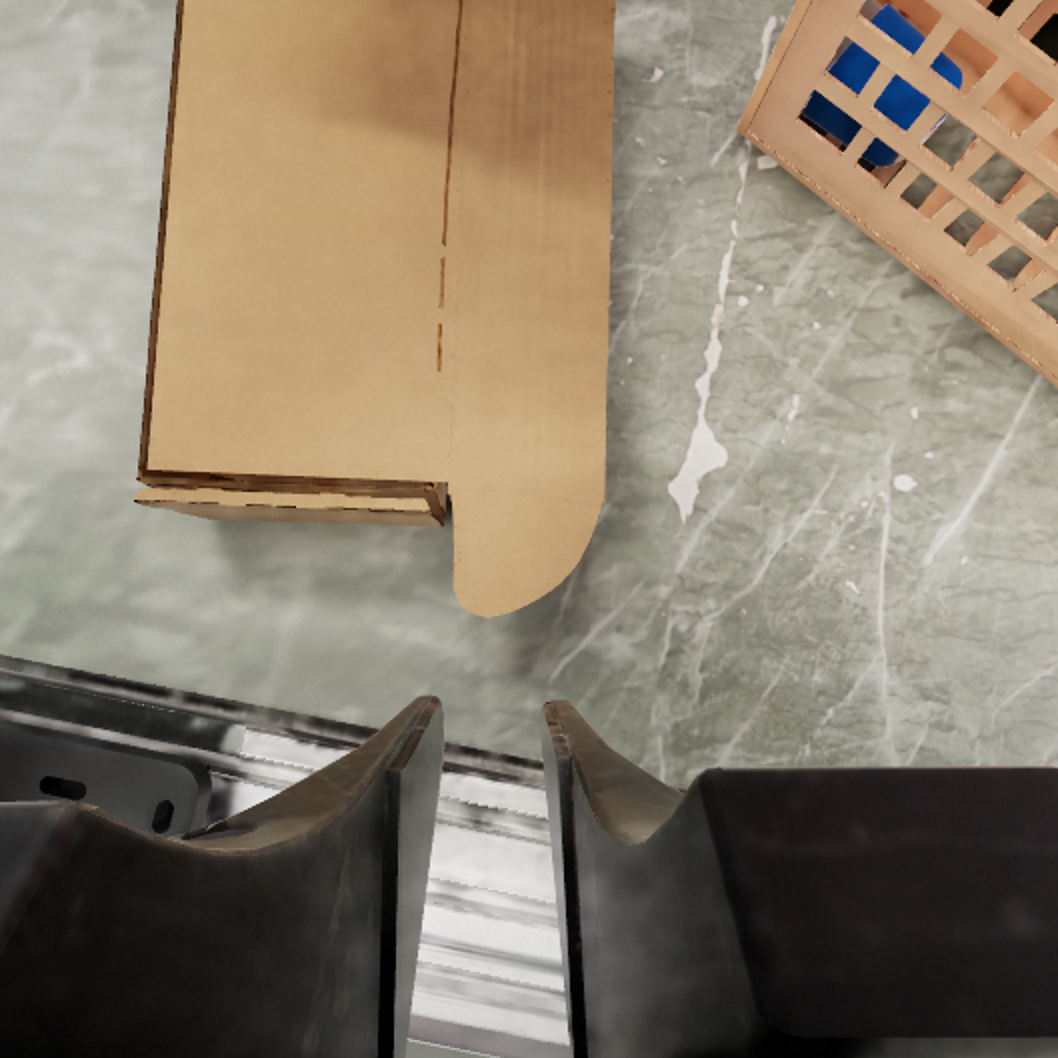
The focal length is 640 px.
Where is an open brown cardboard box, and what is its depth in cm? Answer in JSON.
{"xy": [473, 93], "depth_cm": 21.0}
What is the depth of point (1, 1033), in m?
0.029
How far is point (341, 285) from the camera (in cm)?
20.2
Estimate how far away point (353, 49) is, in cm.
20.9
